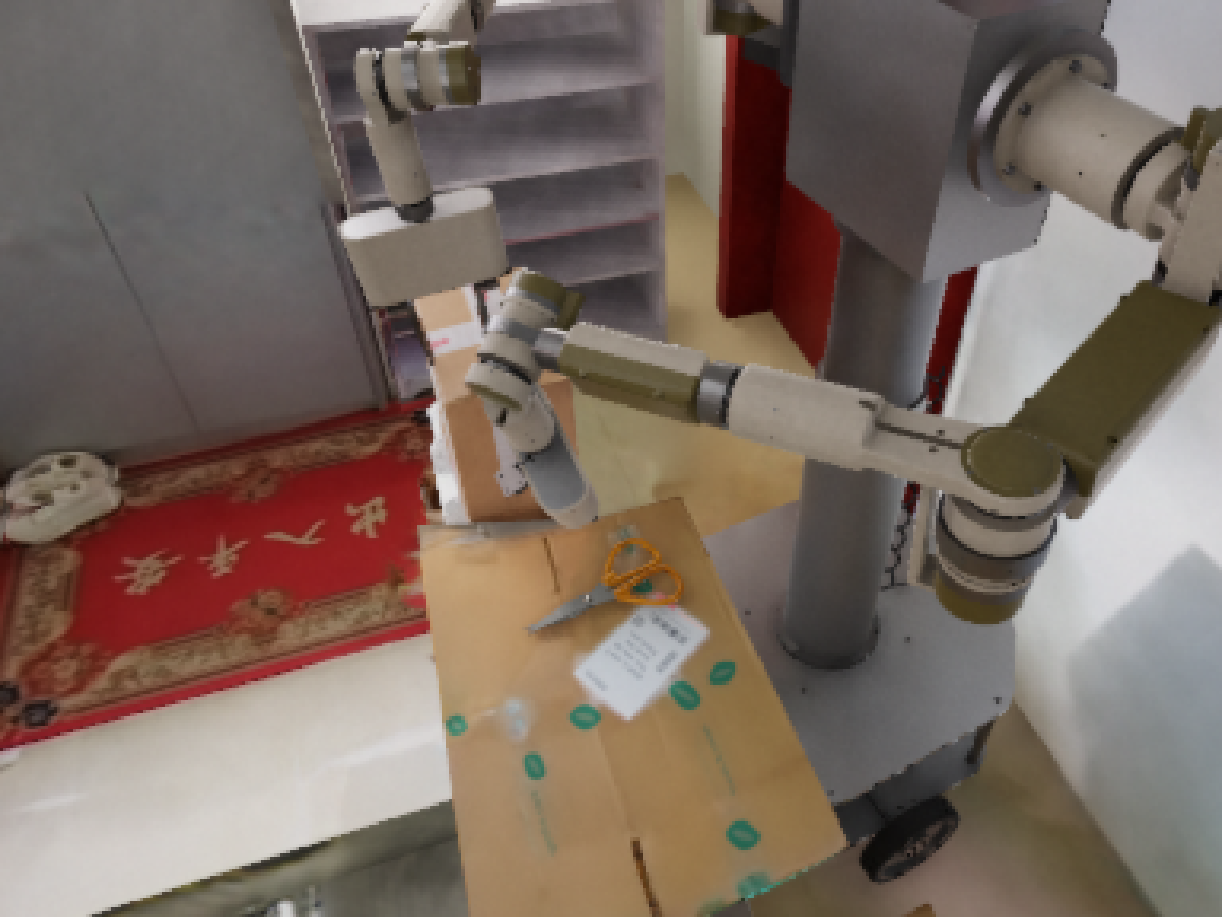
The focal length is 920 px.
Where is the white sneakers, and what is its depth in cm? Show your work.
Pixel: (87, 485)
Edge pixels: (50, 466), (73, 533)
Apparent size = √((73 − 50)² + (533 − 466)²) = 71 px
True size ≈ 18.0 cm
Depth = focal length × true size / apparent size = 920 × 18.0 / 71 = 233.2 cm
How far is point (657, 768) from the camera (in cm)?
90.0
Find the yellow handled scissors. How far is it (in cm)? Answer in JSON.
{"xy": [609, 597], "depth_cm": 104.0}
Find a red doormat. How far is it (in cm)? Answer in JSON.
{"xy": [275, 514], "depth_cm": 235.1}
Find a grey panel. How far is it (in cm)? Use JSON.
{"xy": [319, 148], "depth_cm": 208.0}
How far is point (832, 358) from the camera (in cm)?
122.2
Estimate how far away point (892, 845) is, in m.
1.58
